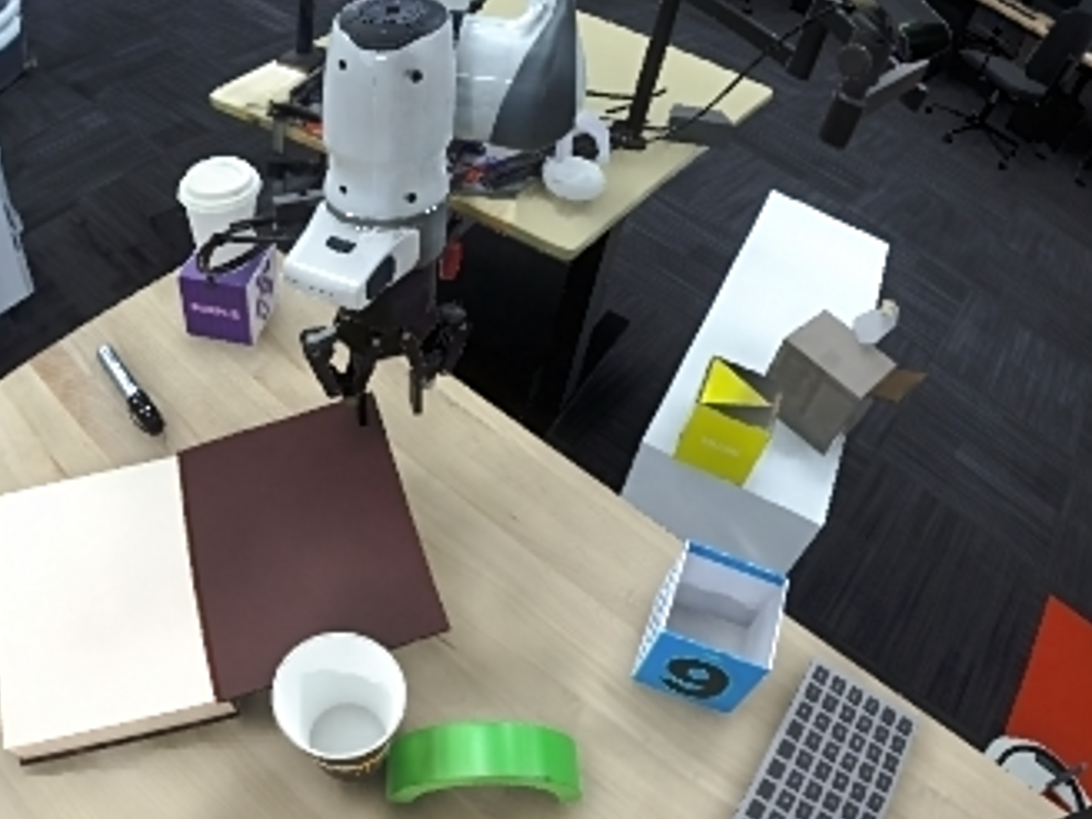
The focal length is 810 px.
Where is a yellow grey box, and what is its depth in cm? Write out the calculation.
Position in the image: (740, 437)
Edge pixels: (710, 472), (751, 370)
Size in pixels = sqrt((751 - 710)^2 + (472 - 370)^2) = 110 px
Actual size ≈ 16.0 cm
Distance = focal length * actual size / size in pixels = 810 * 16.0 / 110 = 117.8 cm
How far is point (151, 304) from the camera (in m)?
0.783
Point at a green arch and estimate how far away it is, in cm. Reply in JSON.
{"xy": [527, 744], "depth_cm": 54.3}
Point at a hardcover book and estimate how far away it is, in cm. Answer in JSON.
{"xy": [101, 570], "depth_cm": 55.8}
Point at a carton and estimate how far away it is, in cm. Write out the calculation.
Position in the image: (843, 367)
Edge pixels: (808, 322), (868, 405)
Size in pixels = sqrt((868 - 808)^2 + (405 - 322)^2) = 102 px
Actual size ≈ 16.2 cm
Distance = focal length * actual size / size in pixels = 810 * 16.2 / 102 = 128.6 cm
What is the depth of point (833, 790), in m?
0.624
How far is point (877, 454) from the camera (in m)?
2.219
